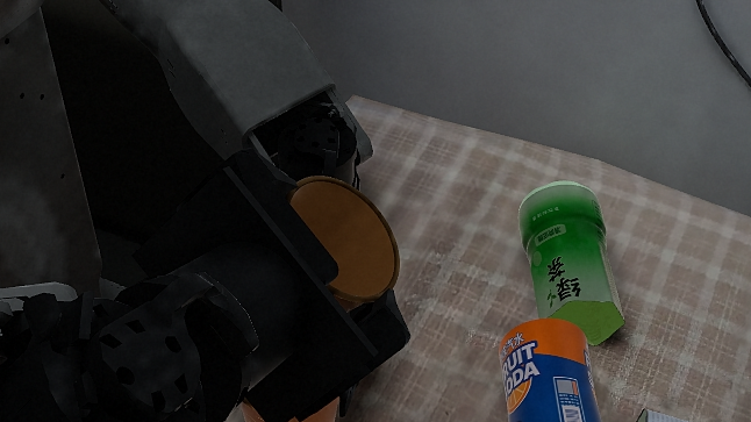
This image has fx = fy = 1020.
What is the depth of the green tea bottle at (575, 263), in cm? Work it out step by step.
Actual size ≈ 6.1 cm
Edges: (531, 273), (607, 256)
Size in pixels = √((607 − 531)² + (273 − 256)²) = 78 px
Distance = focal length × actual size ÷ size in pixels = 1020 × 6.1 ÷ 78 = 79.8 cm
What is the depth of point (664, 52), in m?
0.882
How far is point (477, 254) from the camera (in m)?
0.835
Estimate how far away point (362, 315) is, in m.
0.516
